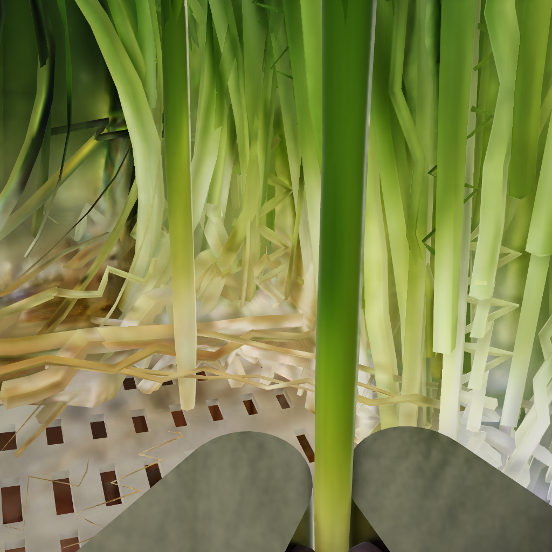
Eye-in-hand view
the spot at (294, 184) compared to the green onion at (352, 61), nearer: The green onion at (352, 61).
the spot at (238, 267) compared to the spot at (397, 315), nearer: The spot at (397, 315).
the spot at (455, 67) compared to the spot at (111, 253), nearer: The spot at (455, 67).
